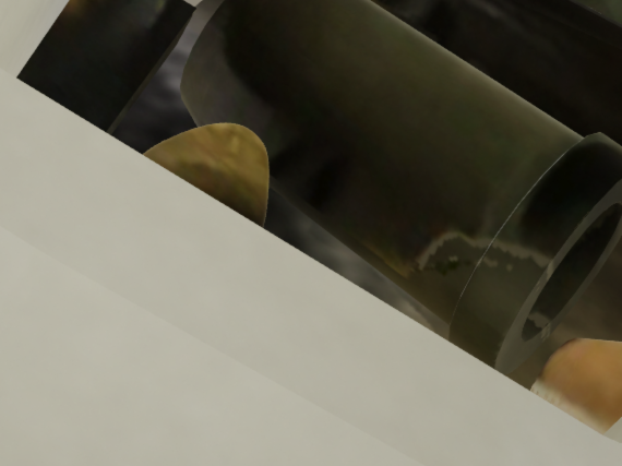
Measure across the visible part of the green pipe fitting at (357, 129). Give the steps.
True span ≈ 10.2 cm
Opposite edges: (202, 31), (592, 279)
Apparent span = √((592 − 202)² + (279 − 31)²) = 462 px
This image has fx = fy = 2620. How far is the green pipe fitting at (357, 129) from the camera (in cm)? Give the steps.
Distance = focal length × true span ÷ apparent span = 2620 × 10.2 ÷ 462 = 57.8 cm
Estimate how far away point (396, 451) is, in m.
0.440
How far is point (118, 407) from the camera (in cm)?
45.0
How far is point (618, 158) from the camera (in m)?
0.547
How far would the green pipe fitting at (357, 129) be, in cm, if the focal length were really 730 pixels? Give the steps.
Distance = focal length × true span ÷ apparent span = 730 × 10.2 ÷ 462 = 16.1 cm
